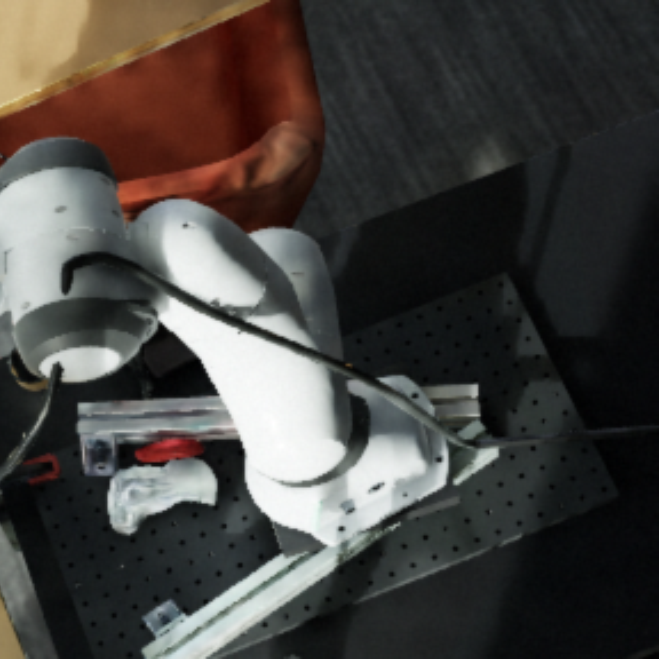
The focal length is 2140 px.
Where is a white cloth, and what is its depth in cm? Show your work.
Position in the image: (172, 481)
Edge pixels: (107, 508), (210, 470)
Span in pixels = sqrt((210 - 107)**2 + (508 - 470)**2) = 110 px
Actual span ~ 12.5 cm
Depth = focal length * actual span / span in pixels = 2140 * 12.5 / 110 = 243.2 cm
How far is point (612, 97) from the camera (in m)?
3.417
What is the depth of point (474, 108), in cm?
345.0
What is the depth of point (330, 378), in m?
2.006
